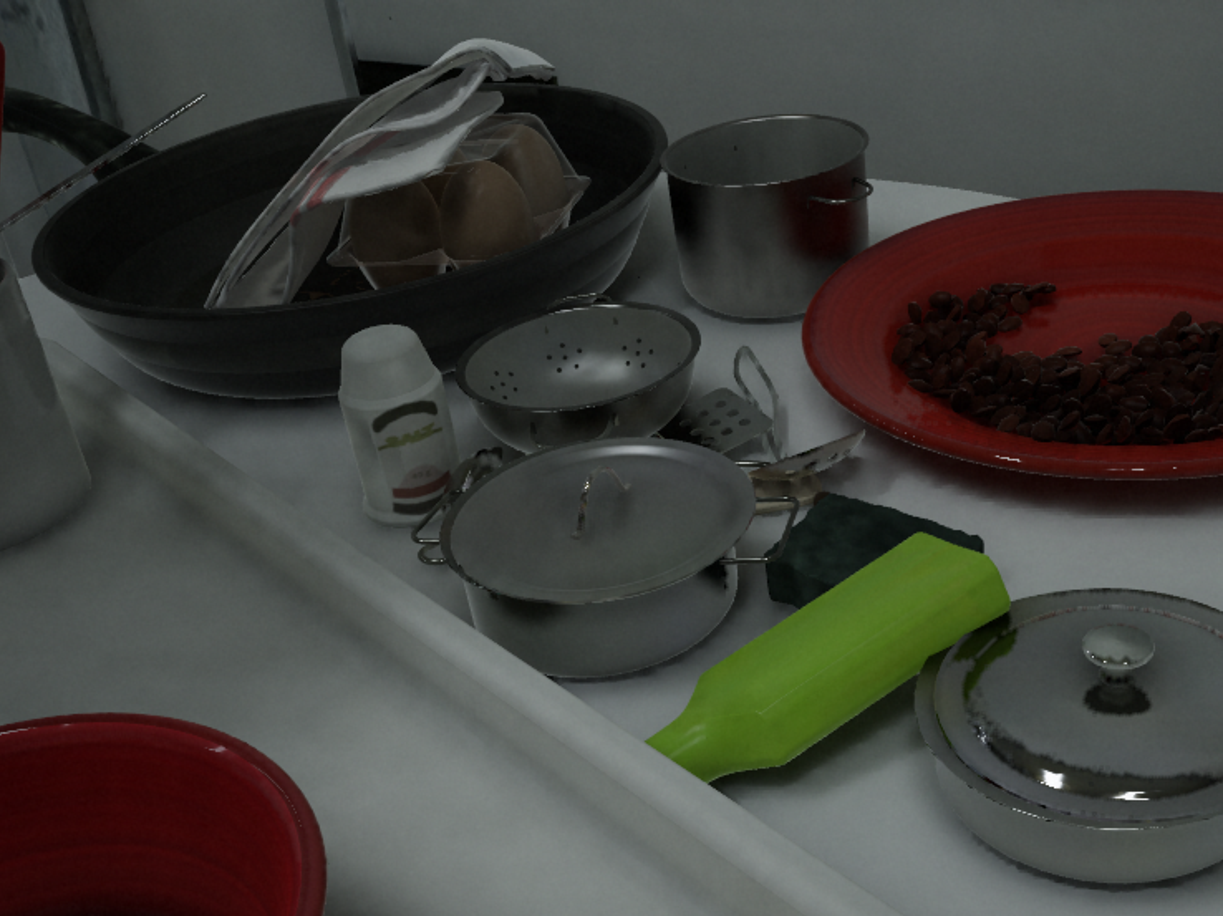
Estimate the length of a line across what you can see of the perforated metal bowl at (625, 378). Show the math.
Actual span ≈ 9.2 cm
Edge pixels: (459, 386), (696, 356)
Apparent span = √((696 - 459)² + (386 - 356)²) = 239 px
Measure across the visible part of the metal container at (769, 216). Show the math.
Actual span ≈ 8.8 cm
Edge pixels: (674, 228), (868, 204)
Apparent span = √((868 - 674)² + (228 - 204)²) = 195 px
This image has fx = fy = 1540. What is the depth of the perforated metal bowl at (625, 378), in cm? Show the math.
Depth = focal length · actual span / apparent span = 1540 · 9.2 / 239 = 59.3 cm
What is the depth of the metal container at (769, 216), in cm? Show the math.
Depth = focal length · actual span / apparent span = 1540 · 8.8 / 195 = 69.5 cm
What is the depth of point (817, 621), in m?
0.450
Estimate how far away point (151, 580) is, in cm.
56.6
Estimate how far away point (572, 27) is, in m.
1.059
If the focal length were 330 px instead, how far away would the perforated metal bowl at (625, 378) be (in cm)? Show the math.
Depth = focal length · actual span / apparent span = 330 · 9.2 / 239 = 12.7 cm
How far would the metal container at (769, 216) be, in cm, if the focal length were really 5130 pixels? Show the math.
Depth = focal length · actual span / apparent span = 5130 · 8.8 / 195 = 231.5 cm
